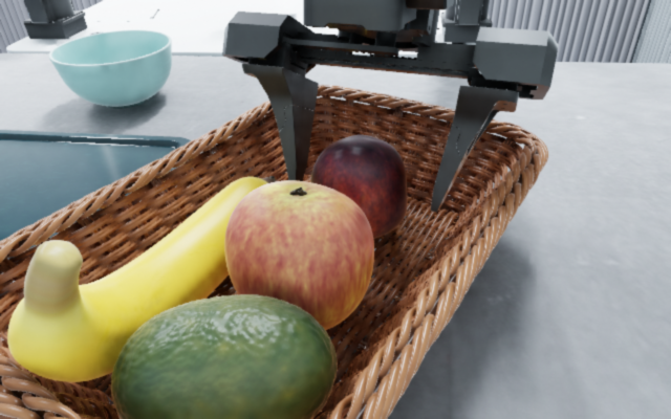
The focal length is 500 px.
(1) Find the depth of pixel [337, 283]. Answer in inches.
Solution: 8.6 in
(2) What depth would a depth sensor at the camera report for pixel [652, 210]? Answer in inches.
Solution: 14.0 in
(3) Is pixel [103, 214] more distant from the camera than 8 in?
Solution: Yes
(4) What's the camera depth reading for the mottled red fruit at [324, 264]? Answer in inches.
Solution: 8.4 in
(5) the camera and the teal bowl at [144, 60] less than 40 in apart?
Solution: Yes
